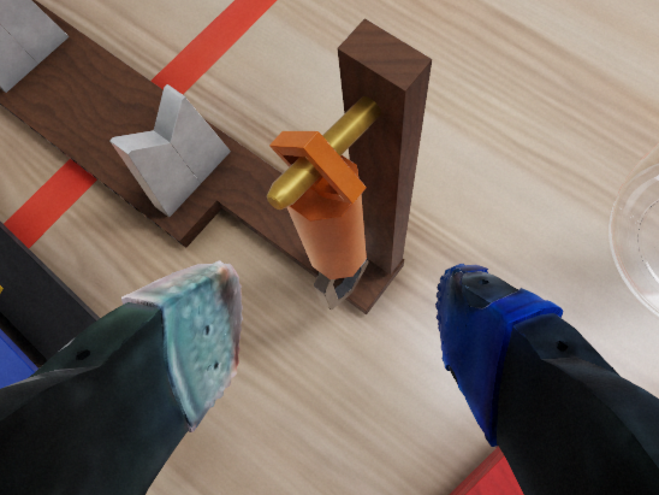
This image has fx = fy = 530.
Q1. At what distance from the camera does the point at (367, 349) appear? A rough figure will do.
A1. 24 cm.

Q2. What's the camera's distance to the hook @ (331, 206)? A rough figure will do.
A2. 12 cm.

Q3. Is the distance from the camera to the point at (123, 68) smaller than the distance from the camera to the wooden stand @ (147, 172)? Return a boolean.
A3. False

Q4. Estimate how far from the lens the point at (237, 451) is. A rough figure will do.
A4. 23 cm.

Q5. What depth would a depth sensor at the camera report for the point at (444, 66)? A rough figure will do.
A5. 29 cm.

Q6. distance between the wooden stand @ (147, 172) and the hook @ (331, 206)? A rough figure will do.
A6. 13 cm.

